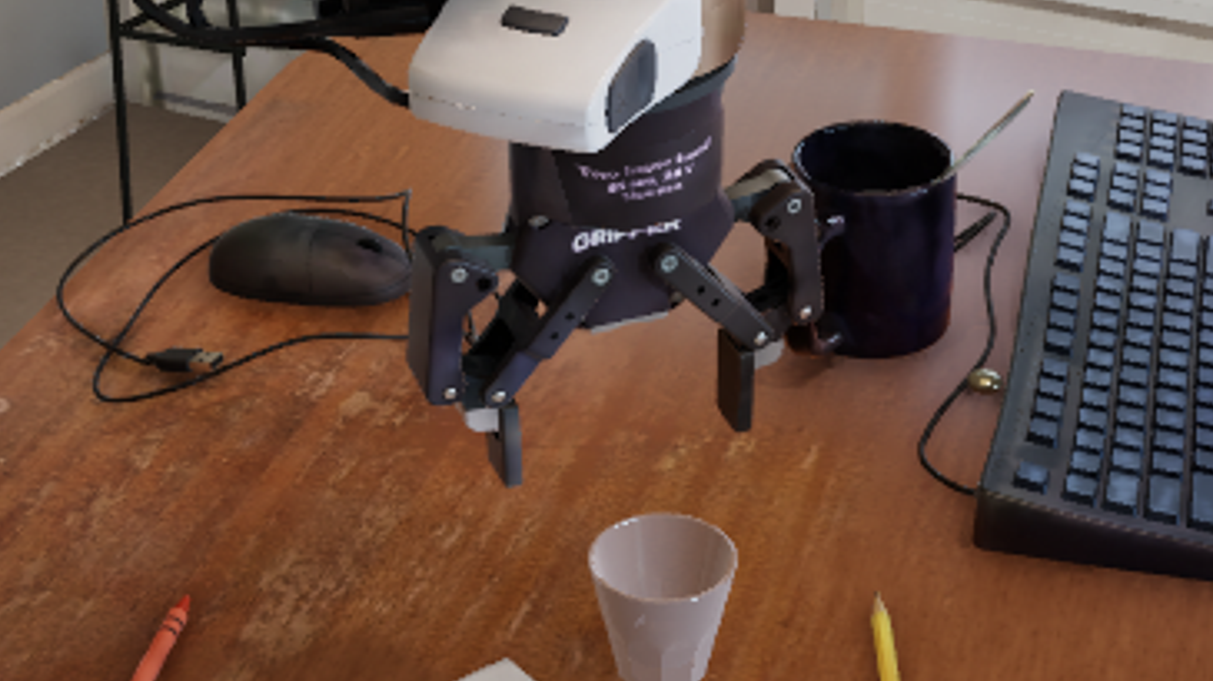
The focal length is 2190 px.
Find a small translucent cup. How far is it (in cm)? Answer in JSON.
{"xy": [666, 626], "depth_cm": 84.5}
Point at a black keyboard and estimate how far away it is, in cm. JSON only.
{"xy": [1138, 260], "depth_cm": 114.9}
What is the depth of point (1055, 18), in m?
2.606
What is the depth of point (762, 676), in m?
0.890
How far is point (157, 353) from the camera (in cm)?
106.9
